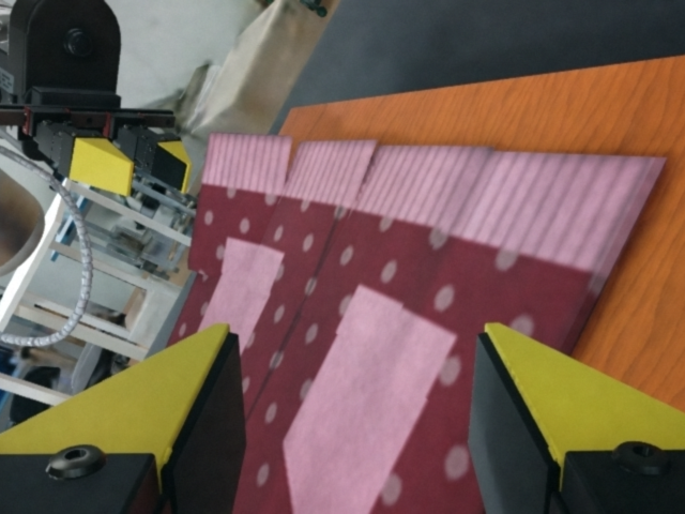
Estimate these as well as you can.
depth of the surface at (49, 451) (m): 0.06
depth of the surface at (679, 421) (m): 0.06
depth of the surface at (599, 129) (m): 0.18
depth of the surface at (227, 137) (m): 0.37
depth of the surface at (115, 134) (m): 0.43
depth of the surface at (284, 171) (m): 0.34
